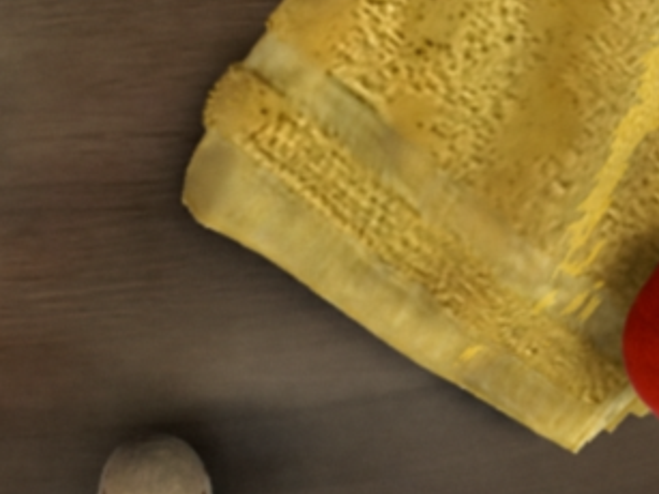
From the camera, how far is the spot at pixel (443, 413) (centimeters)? 23 centimeters.
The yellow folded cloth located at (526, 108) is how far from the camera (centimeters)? 16 centimeters.
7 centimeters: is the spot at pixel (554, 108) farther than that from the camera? Yes.
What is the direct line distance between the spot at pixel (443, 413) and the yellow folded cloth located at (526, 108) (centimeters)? 11 centimeters.
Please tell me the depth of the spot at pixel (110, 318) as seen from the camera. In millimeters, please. 200 millimeters.
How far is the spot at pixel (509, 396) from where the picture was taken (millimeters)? 205 millimeters.
